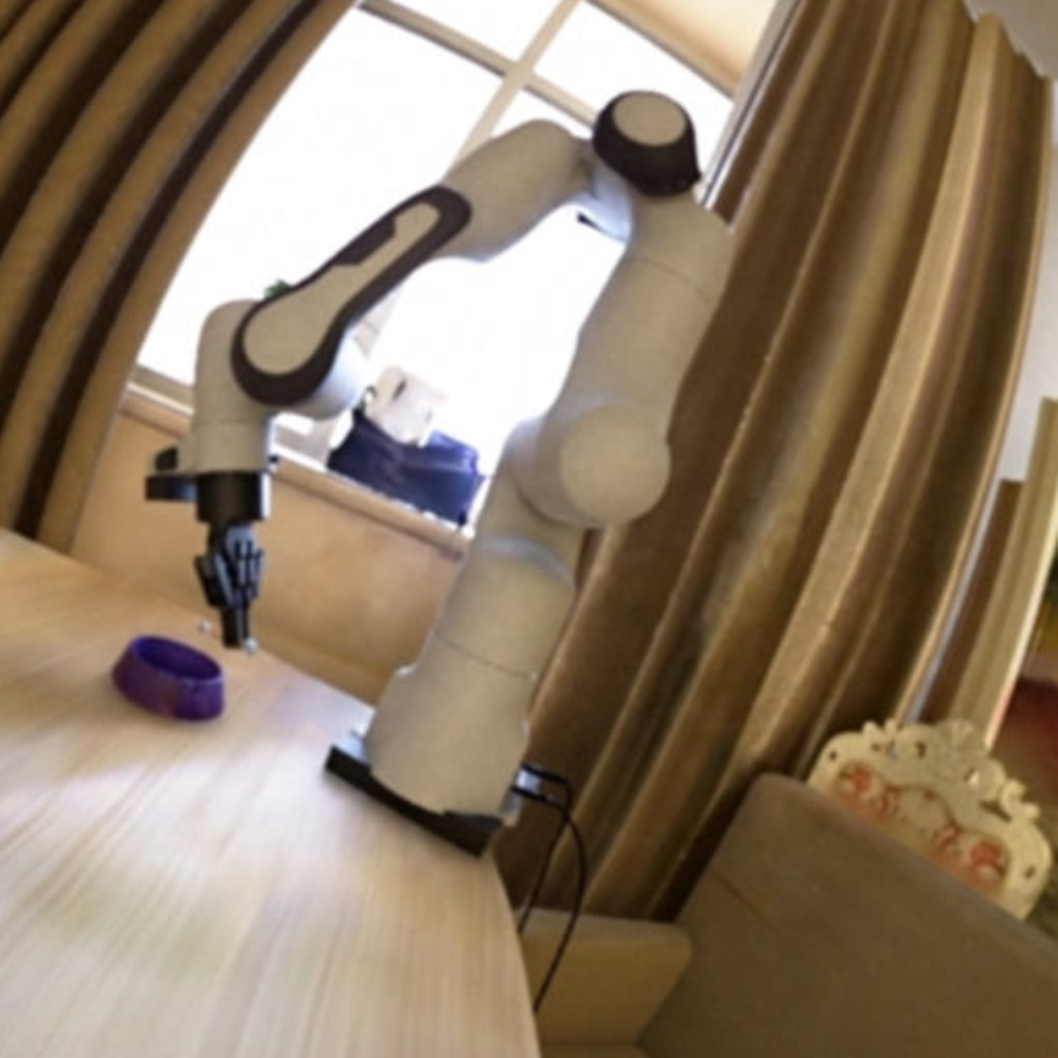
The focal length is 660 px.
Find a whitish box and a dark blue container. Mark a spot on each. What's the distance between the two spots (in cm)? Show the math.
Whitish box: at (421, 400), depth ≈ 102.3 cm
Dark blue container: at (392, 466), depth ≈ 101.1 cm
Gap across the image ≈ 11.8 cm
Depth gap = 102.3 − 101.1 = 1.2 cm
Total distance = √(gap across the image² + depth gap²) = √(11.8² + 1.2²) = 11.9 cm
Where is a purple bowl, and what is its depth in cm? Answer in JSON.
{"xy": [177, 686], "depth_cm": 52.4}
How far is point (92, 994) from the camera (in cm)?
21.8
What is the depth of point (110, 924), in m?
0.268
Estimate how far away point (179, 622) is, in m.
0.763
